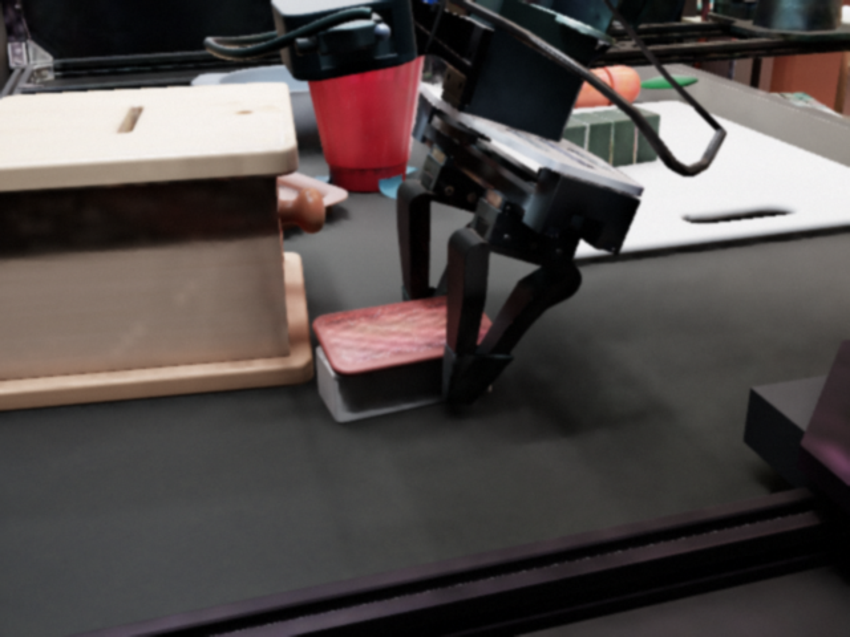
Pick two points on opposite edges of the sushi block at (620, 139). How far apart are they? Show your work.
Physical size ≈ 4.6 cm
Endpoints: (609, 110), (630, 164)
Size in pixels = √((630 − 609)² + (164 − 110)²) = 58 px
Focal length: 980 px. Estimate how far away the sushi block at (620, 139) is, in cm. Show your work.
Depth = focal length × physical size / size in pixels = 980 × 4.6 / 58 = 77.7 cm
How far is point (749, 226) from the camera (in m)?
0.611
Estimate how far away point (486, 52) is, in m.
0.375
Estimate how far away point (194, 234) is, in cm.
42.0
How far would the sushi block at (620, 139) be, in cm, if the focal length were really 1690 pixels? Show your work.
Depth = focal length × physical size / size in pixels = 1690 × 4.6 / 58 = 134.0 cm
